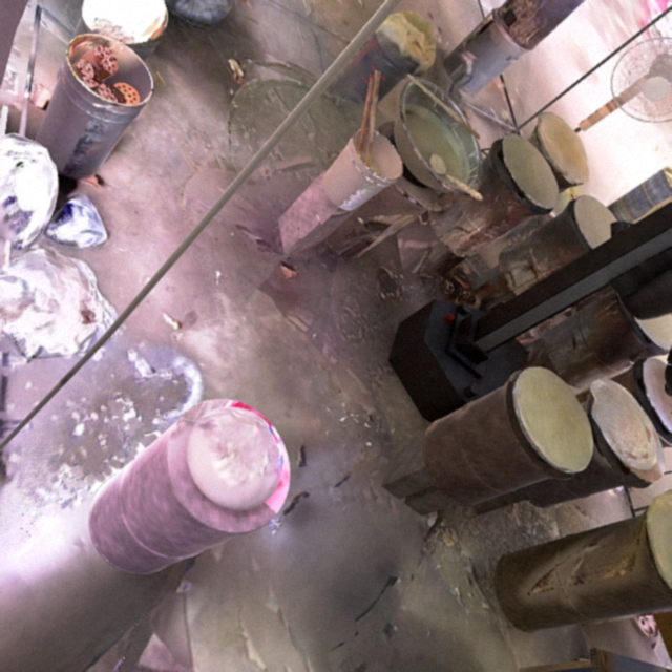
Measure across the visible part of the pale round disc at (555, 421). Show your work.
True span ≈ 39.8 cm
Endpoints: (525, 370), (584, 469)
Span in the image = √((584 − 525)² + (469 − 370)²) = 115 px
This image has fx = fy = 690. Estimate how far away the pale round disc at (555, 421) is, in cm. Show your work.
Depth = focal length × true span / span in the image = 690 × 39.8 / 115 = 238.8 cm
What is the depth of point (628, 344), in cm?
329.0
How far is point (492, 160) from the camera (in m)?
3.144
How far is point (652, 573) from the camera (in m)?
2.513
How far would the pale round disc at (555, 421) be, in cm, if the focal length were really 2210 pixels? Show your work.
Depth = focal length × true span / span in the image = 2210 × 39.8 / 115 = 764.9 cm
